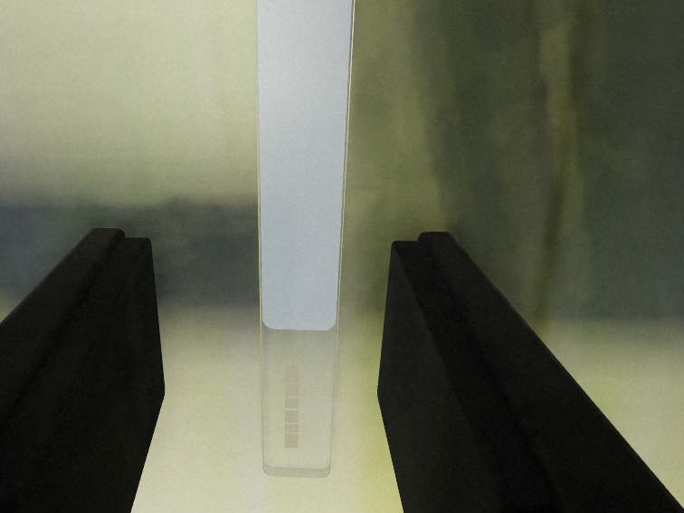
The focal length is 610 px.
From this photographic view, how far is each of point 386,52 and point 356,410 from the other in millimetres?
60

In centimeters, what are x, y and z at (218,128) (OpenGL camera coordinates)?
(-1.8, 1.8, -8.7)

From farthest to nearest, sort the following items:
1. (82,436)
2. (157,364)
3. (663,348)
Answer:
(663,348) → (157,364) → (82,436)

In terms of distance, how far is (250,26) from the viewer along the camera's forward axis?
0.082m

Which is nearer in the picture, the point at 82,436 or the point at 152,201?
the point at 82,436

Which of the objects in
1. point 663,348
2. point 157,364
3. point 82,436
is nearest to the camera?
point 82,436

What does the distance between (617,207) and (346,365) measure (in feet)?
0.159

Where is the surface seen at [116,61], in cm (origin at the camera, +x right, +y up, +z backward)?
(-3.1, 2.7, -8.3)

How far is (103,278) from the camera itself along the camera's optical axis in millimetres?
58

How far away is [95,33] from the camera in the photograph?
0.081m

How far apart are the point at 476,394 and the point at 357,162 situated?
52mm

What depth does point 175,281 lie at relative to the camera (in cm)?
9.7

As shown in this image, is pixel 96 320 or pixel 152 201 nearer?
pixel 96 320

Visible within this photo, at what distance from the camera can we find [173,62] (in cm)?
8.3

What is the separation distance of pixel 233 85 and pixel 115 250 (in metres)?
0.032

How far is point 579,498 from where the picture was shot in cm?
3.5

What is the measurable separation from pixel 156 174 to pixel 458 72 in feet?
0.147

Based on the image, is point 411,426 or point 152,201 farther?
point 152,201

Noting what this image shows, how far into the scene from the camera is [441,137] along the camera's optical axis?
0.292 feet

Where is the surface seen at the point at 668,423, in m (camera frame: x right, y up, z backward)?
(0.057, -0.030, -0.111)

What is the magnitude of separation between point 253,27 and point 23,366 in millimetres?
56

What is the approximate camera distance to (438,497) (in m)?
0.049

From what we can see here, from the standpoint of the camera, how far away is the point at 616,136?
0.090 m
